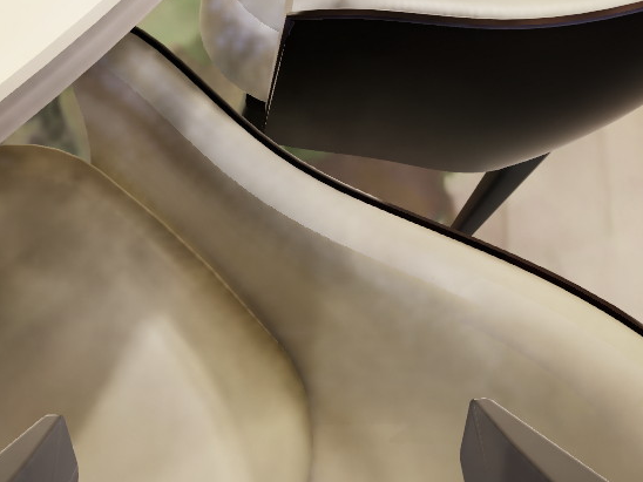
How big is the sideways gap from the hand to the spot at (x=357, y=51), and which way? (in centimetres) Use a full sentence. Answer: To be in line with the spot at (x=357, y=51), the fingertips should slide 7.9 cm to the right.
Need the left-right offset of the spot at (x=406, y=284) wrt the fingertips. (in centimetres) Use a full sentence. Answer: The sideways correction needed to align the end effector with the spot at (x=406, y=284) is 7.9 cm to the right.
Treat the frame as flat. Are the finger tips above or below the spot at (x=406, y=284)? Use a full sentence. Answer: The finger tips appear below the spot at (x=406, y=284) in the frame.
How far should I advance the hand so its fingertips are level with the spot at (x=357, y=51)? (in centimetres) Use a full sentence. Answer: Along the tool axis, the spot at (x=357, y=51) sits beyond the tool tip by 43.7 cm.
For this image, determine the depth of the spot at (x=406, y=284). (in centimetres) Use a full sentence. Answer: Relative to the camera, the spot at (x=406, y=284) sits at a depth of 34.7 cm.
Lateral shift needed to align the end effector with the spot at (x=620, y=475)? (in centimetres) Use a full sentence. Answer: Measured sideways from the fingers, the position of the spot at (x=620, y=475) is 13.0 cm to the right.
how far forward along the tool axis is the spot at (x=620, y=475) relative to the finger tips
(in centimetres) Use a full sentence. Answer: The remaining forward travel before the fingers are even with the spot at (x=620, y=475) is 8.0 cm.
